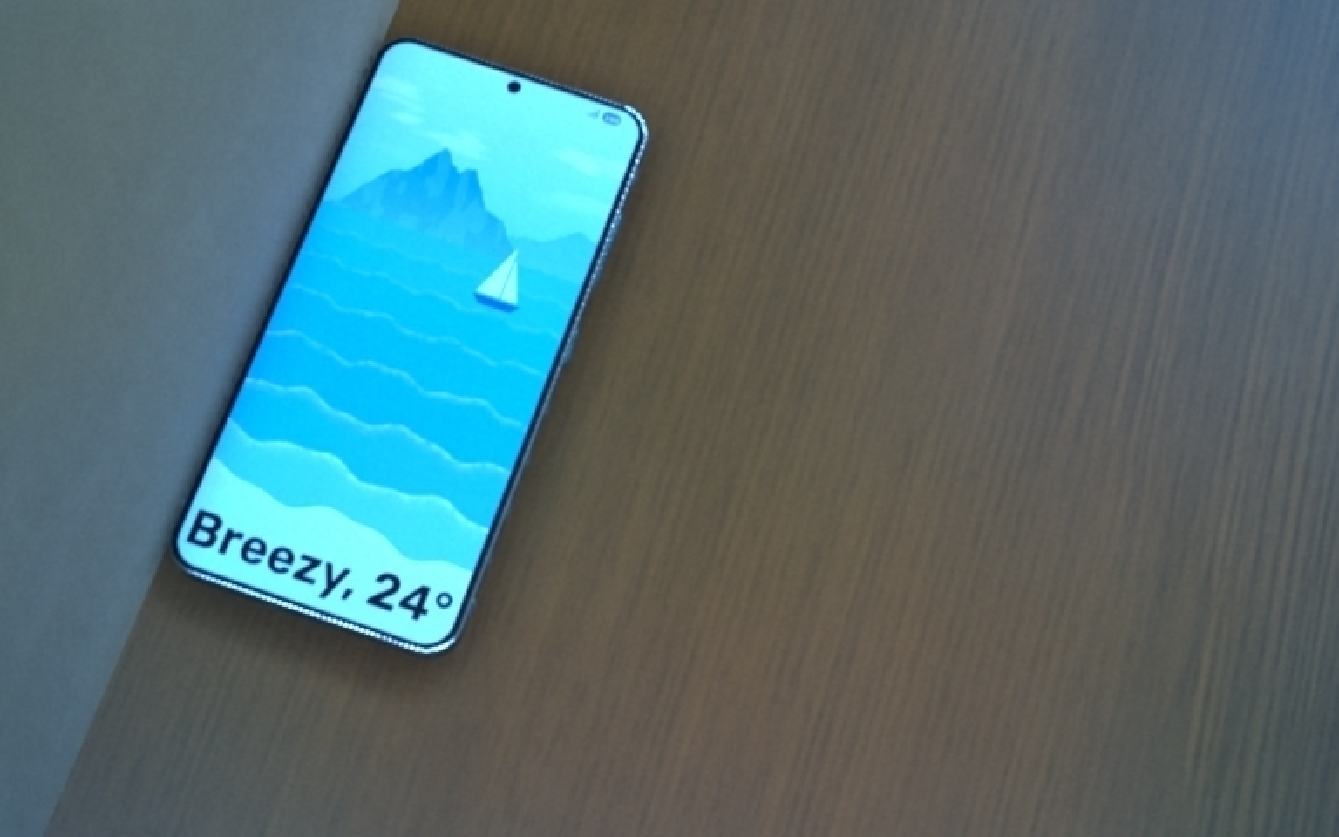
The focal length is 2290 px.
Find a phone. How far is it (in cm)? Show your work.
Location: (419, 323)
Endpoints: (304, 618), (513, 69)
Span in the image = sqrt((513 - 304)^2 + (618 - 69)^2) = 587 px
Actual span ≈ 14.7 cm
Depth = focal length * actual span / span in the image = 2290 * 14.7 / 587 = 57.3 cm
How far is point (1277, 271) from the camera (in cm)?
57.8
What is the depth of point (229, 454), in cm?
53.4
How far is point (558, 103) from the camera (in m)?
0.566
